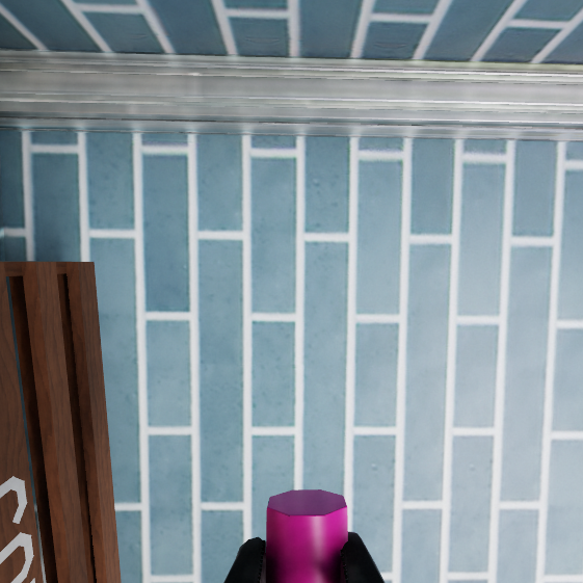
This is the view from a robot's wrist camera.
* **nearer the camera, the rod at (x=293, y=530) or the spot at (x=517, y=547):** the rod at (x=293, y=530)
* **depth at the spot at (x=62, y=491):** 18.7 centimeters
* **depth at the spot at (x=549, y=190):** 30.6 centimeters
* **the spot at (x=156, y=320) depth from viewpoint:** 31.2 centimeters
* **estimated depth of the spot at (x=309, y=41):** 26.4 centimeters
* **distance from camera to the spot at (x=60, y=137):** 32.0 centimeters
